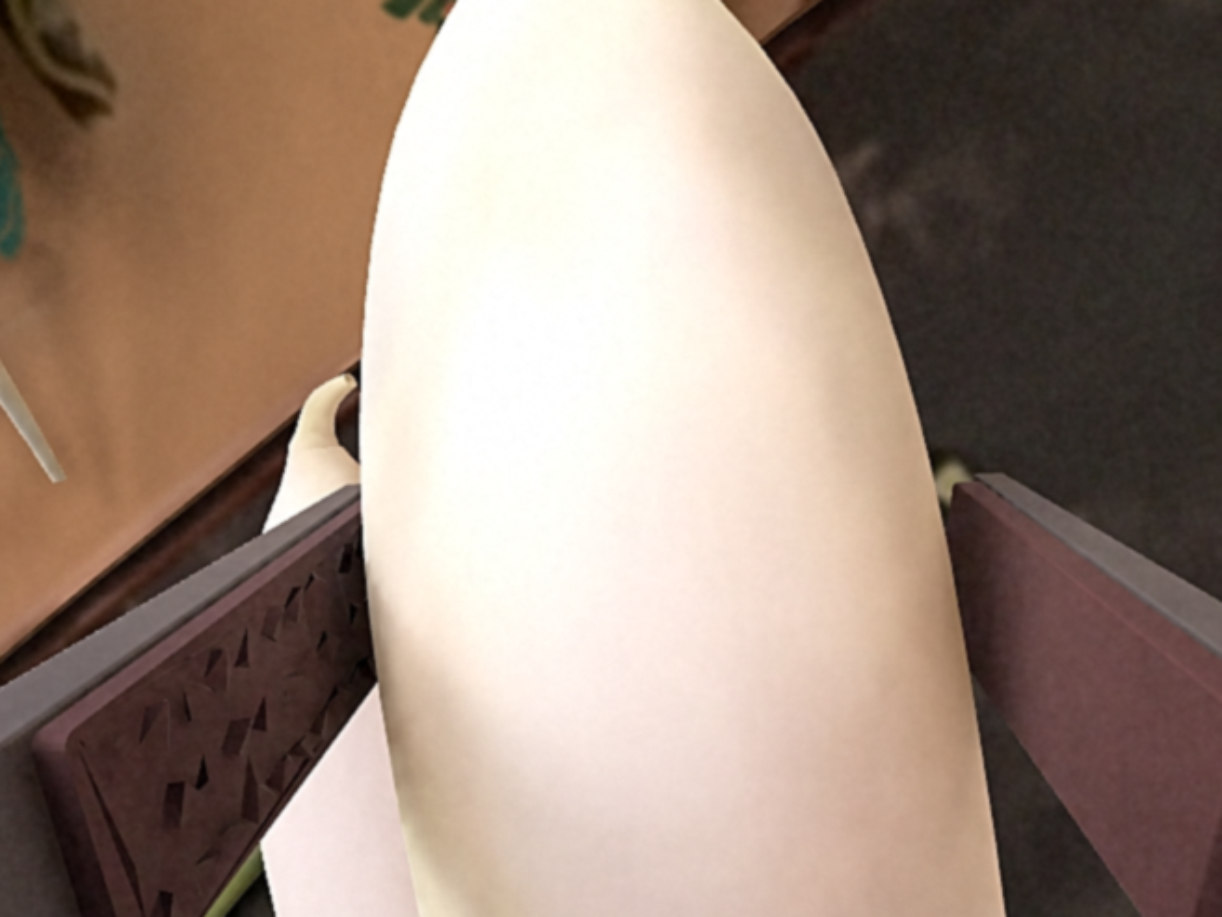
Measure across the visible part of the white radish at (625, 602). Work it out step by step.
True size ≈ 5.6 cm
Endpoints: (372, 641), (948, 553)
Size in the image = √((948 − 372)² + (641 − 553)²) = 583 px
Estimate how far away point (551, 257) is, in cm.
6.3
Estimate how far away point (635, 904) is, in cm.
6.5
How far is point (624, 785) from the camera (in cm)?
6.4
